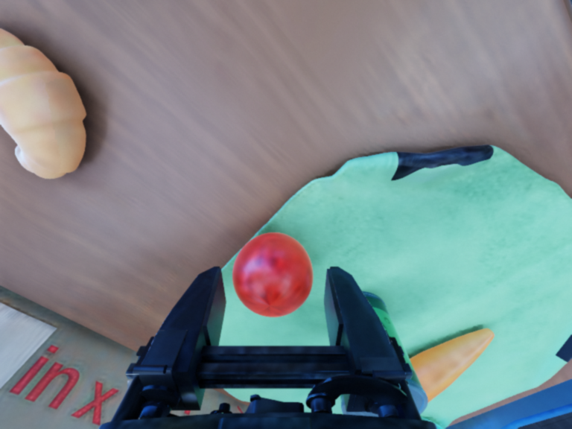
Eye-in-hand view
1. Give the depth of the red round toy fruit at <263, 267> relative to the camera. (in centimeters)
About 11.4 cm
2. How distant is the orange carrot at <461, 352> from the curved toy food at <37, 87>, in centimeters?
About 28.9 cm
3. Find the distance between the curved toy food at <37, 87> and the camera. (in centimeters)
About 9.6 cm
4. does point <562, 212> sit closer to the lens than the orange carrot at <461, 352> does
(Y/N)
Y
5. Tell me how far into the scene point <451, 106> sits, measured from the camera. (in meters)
About 0.119 m
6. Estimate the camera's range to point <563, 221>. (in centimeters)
About 14.6 cm
